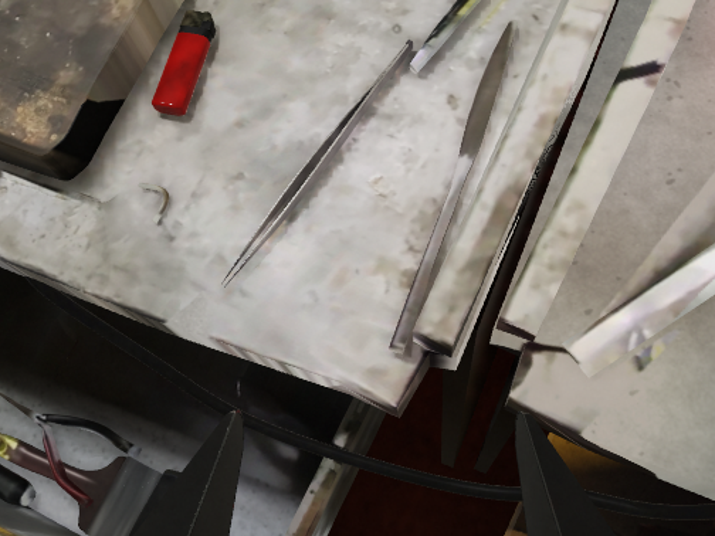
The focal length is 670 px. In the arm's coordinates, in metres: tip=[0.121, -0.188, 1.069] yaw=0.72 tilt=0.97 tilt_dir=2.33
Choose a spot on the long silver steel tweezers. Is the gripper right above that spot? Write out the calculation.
Long silver steel tweezers: at (325, 149)
Spot straight below the gripper: (433, 532)
Error right in the picture ≈ -0.051 m
Error up in the picture ≈ 0.196 m
Picture right, in the arm's axes = (cos(yaw), sin(yaw)) = (cos(0.72), sin(0.72)) = (0.752, 0.659)
Picture up, in the arm's axes = (-sin(yaw), cos(yaw)) = (-0.659, 0.752)
Move = error right · picture right + error up · picture up = -0.051 · (0.752, 0.659) + 0.196 · (-0.659, 0.752) = (-0.168, 0.114) m
Goal = tip + move = (0.121, -0.188) + (-0.168, 0.114) = (-0.047, -0.074) m
Distance to move = √((-0.168)² + 0.114²) = 0.203 m
Lined up (within 0.02 m)? 0.203 ≥ 0.02, so no
